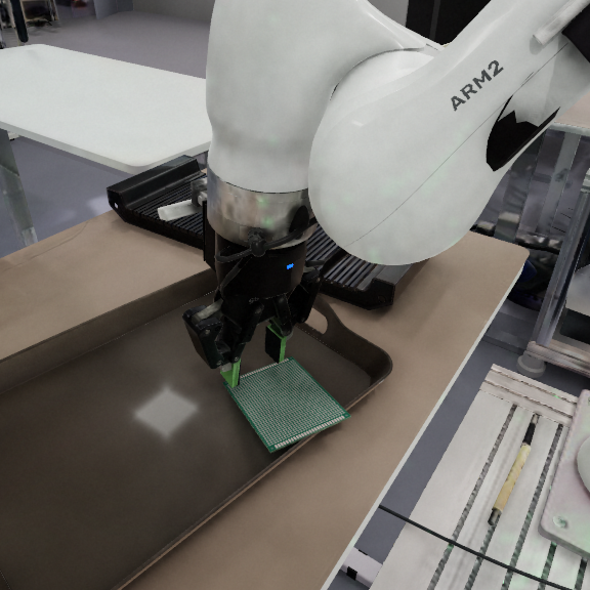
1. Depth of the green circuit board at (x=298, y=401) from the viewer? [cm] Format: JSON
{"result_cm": 51.1}
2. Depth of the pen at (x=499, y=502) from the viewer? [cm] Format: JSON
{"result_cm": 59.7}
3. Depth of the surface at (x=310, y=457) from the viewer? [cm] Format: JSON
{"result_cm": 48.5}
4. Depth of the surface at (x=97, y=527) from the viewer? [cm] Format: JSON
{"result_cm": 42.3}
